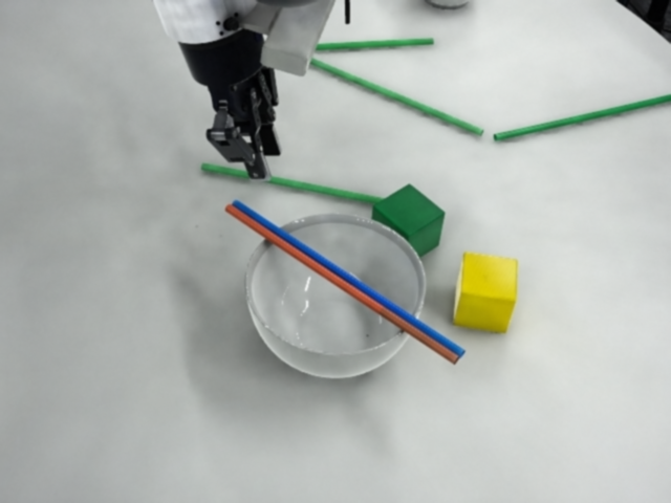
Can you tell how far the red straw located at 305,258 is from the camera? Roughly 780 millimetres
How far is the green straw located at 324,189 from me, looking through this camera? Roughly 949 millimetres
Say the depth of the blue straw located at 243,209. Roughly 814 millimetres
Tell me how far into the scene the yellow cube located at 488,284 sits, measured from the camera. Roughly 821 millimetres
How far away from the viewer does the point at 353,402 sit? Roughly 794 millimetres
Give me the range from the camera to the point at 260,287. Roughly 809 millimetres
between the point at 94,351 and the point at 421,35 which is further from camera The point at 421,35
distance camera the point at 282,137 Roughly 1008 millimetres
